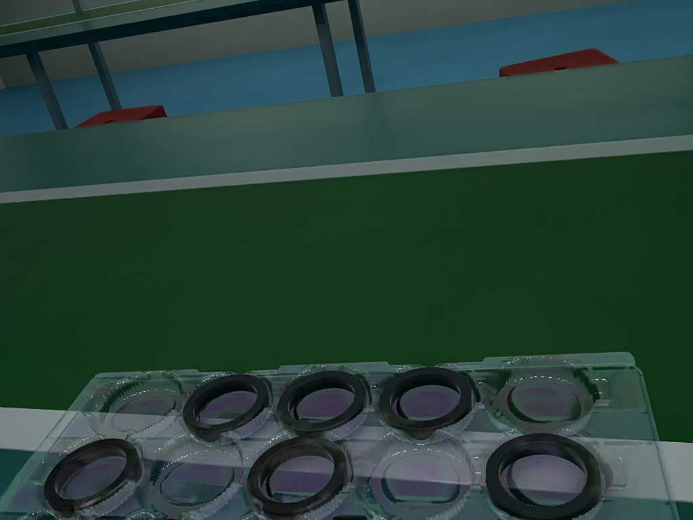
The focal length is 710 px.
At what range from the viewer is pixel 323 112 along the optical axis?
105.2 centimetres

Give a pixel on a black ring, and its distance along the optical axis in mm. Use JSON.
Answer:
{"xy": [502, 455], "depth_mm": 368}

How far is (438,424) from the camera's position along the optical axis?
0.398 m

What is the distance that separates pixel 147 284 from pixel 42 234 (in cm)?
24.9

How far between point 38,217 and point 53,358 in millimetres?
374

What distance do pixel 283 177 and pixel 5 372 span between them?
38.3 cm

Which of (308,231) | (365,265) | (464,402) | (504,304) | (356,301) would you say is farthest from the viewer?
(308,231)

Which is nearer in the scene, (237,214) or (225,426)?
(225,426)

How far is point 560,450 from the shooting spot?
0.371 m

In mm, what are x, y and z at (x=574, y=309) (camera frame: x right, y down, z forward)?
(159, 35, 492)

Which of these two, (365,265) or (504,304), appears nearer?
(504,304)

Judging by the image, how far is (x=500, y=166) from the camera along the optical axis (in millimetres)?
740

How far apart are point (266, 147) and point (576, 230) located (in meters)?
0.494

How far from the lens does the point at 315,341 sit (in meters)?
0.522

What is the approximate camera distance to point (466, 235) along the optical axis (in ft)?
2.036

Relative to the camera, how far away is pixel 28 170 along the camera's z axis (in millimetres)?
1097

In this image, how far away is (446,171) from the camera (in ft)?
2.481

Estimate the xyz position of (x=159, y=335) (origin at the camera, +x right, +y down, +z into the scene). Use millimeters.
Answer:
(-152, 61, 575)
